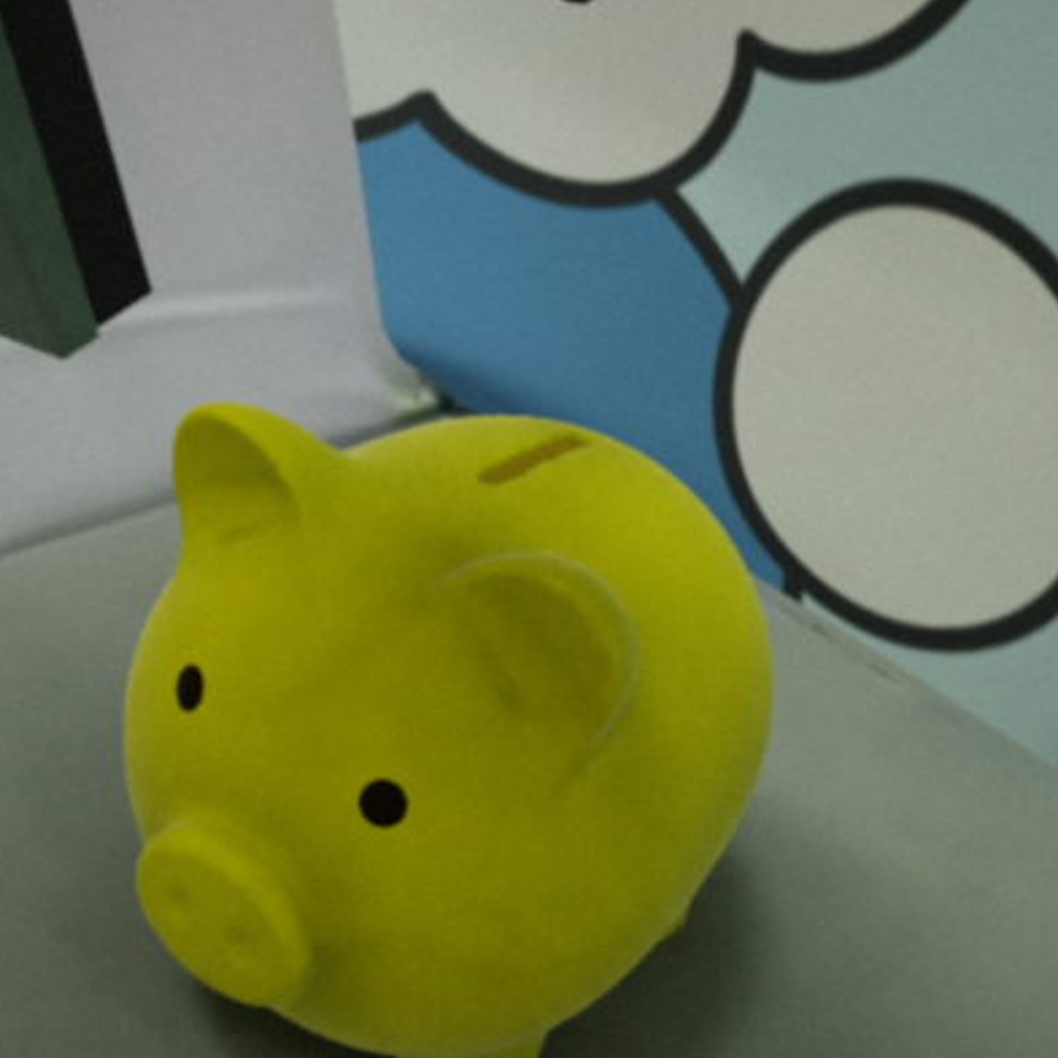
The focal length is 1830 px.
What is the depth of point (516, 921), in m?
0.242
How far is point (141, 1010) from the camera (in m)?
0.295
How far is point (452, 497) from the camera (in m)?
0.253
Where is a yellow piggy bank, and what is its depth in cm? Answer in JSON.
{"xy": [527, 730], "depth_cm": 23.5}
